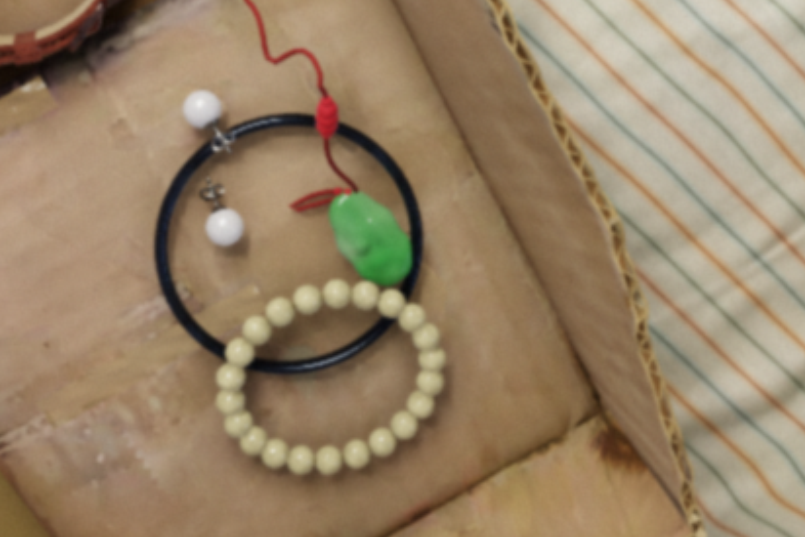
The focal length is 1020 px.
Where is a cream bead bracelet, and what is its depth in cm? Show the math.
Pixel: (301, 463)
Endpoints: (217, 376), (443, 376)
Size in pixels = 443 − 217 = 226 px
Real size ≈ 5.9 cm
Depth = focal length × real size / size in pixels = 1020 × 5.9 / 226 = 26.6 cm
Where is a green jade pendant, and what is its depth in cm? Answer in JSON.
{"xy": [374, 247], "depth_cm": 26.7}
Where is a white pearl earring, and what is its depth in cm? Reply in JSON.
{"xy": [227, 229], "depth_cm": 25.6}
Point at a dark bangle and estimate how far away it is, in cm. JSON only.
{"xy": [163, 243], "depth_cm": 25.8}
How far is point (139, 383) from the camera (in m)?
0.268
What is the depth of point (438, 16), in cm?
24.1
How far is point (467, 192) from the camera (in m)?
0.276
